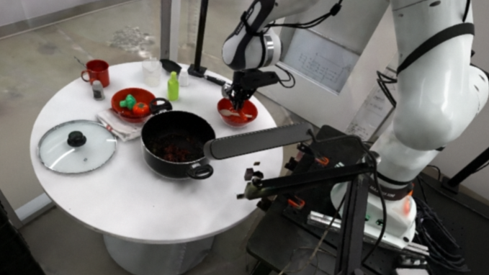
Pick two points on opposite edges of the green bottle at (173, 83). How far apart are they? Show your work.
Real size ~ 12.1 cm
Edge pixels: (172, 100), (174, 71)
Apparent size = sqrt((174 - 172)**2 + (100 - 71)**2) = 29 px
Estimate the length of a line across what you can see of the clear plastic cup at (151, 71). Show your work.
Real size ~ 11.8 cm
Edge pixels: (151, 57), (151, 86)
Apparent size = 86 - 57 = 29 px
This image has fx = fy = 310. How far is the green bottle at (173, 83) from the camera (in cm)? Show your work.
Depth = focal length * real size / apparent size = 310 * 12.1 / 29 = 129.3 cm
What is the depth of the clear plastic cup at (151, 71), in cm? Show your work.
Depth = focal length * real size / apparent size = 310 * 11.8 / 29 = 126.1 cm
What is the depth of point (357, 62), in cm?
201.3
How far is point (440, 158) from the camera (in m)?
2.155
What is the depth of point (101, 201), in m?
0.931
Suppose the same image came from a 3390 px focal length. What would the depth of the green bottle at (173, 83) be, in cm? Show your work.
Depth = focal length * real size / apparent size = 3390 * 12.1 / 29 = 1414.4 cm
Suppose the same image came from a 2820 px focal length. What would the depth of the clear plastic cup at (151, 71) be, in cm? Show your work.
Depth = focal length * real size / apparent size = 2820 * 11.8 / 29 = 1147.4 cm
